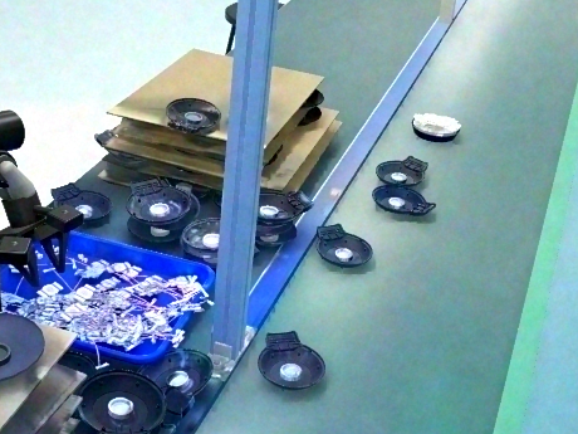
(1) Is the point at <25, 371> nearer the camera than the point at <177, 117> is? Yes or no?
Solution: yes
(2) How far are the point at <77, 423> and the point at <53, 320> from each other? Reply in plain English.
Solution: approx 1.3 ft
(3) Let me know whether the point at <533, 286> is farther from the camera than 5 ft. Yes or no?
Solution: yes
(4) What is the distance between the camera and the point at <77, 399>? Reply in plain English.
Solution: About 3.9 ft.
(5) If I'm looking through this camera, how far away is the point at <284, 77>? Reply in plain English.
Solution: Depth: 7.1 ft.
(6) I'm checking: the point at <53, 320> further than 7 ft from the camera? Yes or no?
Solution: no
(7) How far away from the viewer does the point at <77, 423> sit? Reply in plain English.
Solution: Roughly 4.0 ft.
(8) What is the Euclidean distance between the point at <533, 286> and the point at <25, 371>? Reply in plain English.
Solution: About 3.4 ft.
